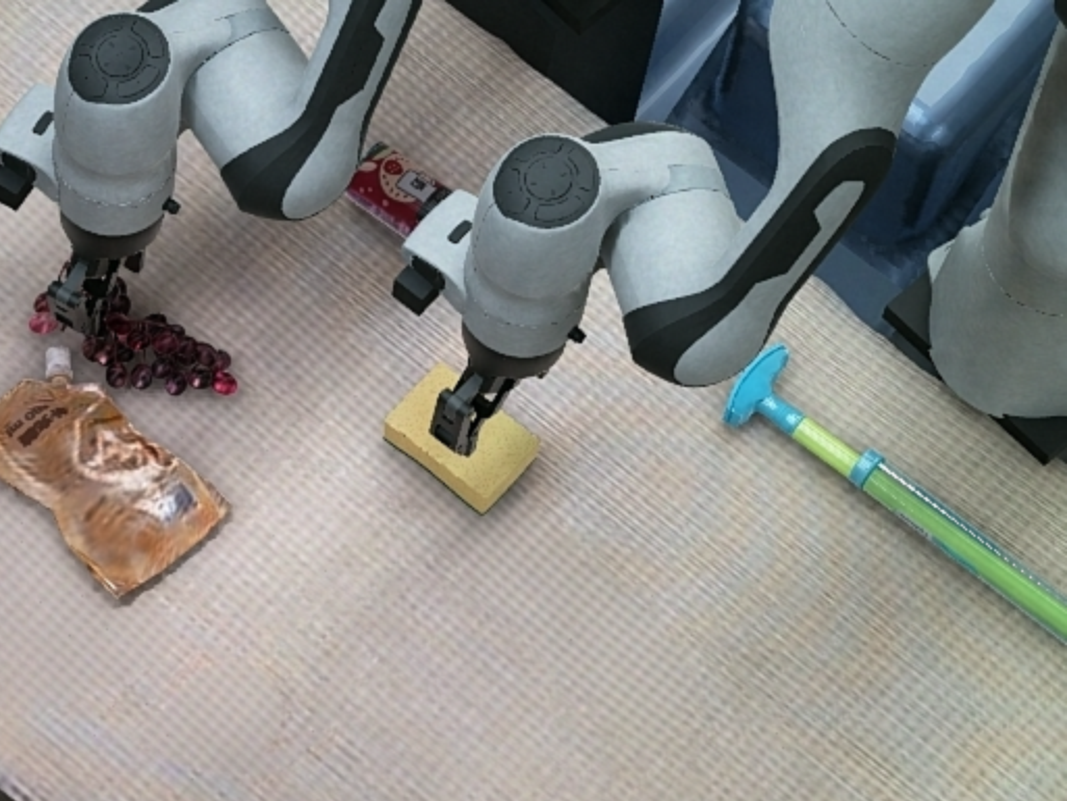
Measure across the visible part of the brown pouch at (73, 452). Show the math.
Actual size: about 18.3 cm
Opposite edges: (10, 391), (179, 555)
Apparent size = sqrt((179 - 10)^2 + (555 - 391)^2) = 235 px
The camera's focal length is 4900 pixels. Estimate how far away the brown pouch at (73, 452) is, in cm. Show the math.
Distance from the camera = focal length * actual size / apparent size = 4900 * 18.3 / 235 = 381.6 cm
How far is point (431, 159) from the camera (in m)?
3.758
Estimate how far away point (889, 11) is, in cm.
310.0
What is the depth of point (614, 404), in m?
3.676
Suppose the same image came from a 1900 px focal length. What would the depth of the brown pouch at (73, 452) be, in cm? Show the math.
Distance from the camera = focal length * actual size / apparent size = 1900 * 18.3 / 235 = 148.0 cm
